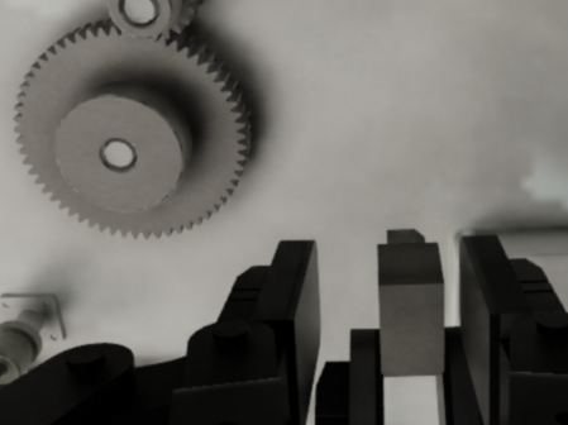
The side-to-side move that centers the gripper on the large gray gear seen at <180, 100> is 5.4 cm left.
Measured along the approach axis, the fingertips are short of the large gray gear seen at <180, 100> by 7.0 cm.
